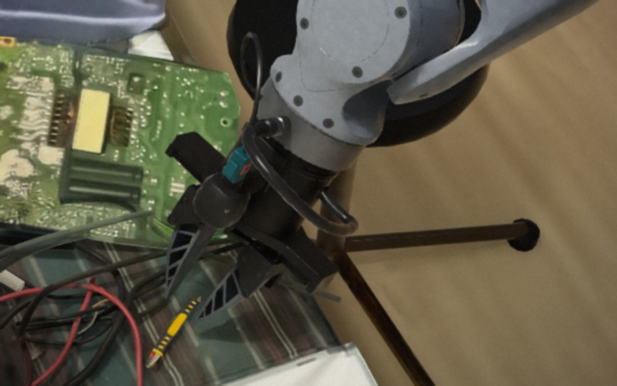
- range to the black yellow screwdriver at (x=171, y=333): 91.0 cm
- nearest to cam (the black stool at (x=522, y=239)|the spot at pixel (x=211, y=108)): the spot at pixel (x=211, y=108)
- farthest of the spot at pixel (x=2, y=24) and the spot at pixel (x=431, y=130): the spot at pixel (x=431, y=130)
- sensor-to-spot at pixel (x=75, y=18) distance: 106.1 cm
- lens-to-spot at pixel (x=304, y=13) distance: 77.5 cm
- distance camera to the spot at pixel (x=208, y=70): 103.6 cm
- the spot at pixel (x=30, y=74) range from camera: 99.8 cm
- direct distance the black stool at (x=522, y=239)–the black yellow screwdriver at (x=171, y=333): 123.4 cm
